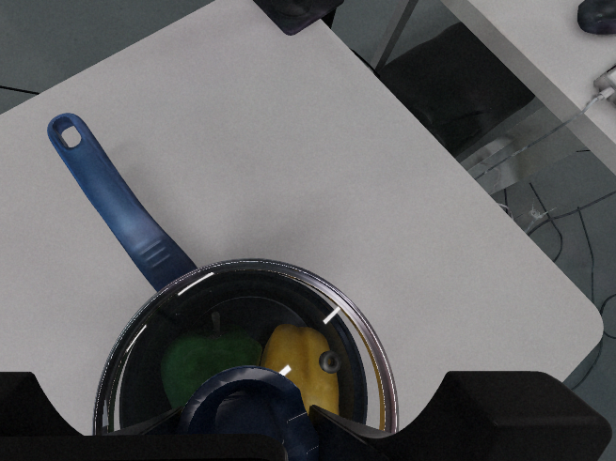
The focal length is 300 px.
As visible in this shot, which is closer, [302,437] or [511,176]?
[302,437]

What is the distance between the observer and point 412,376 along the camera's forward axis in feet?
1.010

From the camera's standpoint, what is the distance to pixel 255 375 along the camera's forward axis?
125 mm

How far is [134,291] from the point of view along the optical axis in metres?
0.278

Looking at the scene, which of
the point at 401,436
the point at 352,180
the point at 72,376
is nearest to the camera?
the point at 401,436

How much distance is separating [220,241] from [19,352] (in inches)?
8.52

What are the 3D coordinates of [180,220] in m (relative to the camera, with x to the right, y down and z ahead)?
(-0.142, -0.011, 0.305)

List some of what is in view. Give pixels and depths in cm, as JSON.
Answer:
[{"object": "pot", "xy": [102, 185], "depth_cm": 20.3}]

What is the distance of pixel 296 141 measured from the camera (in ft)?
1.165

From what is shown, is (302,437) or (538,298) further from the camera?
(538,298)

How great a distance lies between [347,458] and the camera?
0.309ft

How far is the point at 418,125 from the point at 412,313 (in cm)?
22.6

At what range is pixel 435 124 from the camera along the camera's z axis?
0.810 meters

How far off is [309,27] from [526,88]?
738mm

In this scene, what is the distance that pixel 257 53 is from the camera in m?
0.378

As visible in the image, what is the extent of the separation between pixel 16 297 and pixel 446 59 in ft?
3.310

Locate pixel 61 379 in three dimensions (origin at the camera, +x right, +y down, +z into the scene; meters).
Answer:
(-0.234, 0.141, 0.245)

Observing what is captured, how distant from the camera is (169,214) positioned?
0.999 feet
